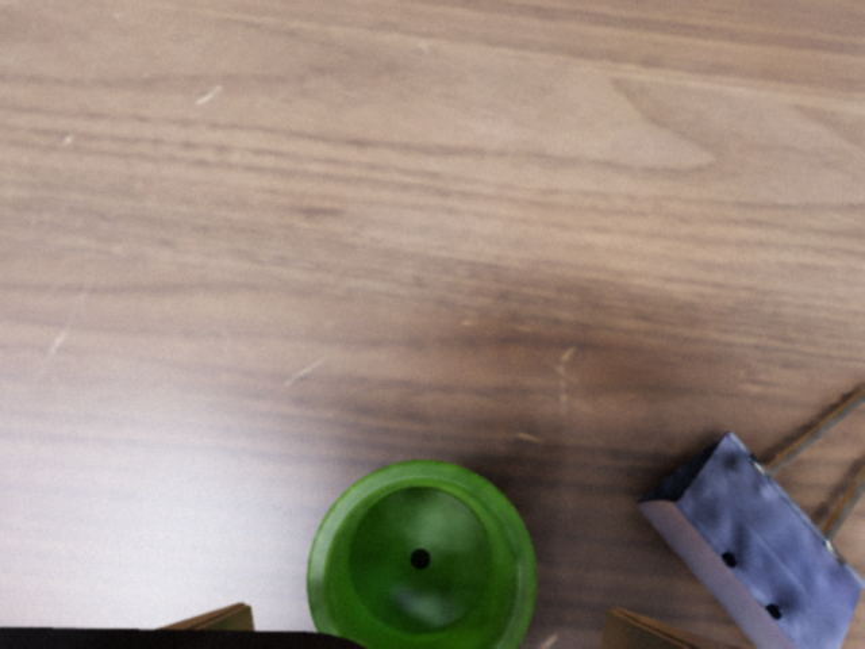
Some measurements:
> What's the camera depth reading for the binder clip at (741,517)? Round it.
It's about 17 centimeters away.
> how much to move the arm left or right and up or down so it lines up with the binder clip
Round it.
Move 8 centimeters right and 0 centimeters up to align with the binder clip.
> Follow the gripper's pointing line: does it get within 4.8 centimeters of the point at (542,568)? (yes/no)
yes
> Am I, at my fingertips, closer than 8 centimeters to the point at (850,177)? (yes/no)
no
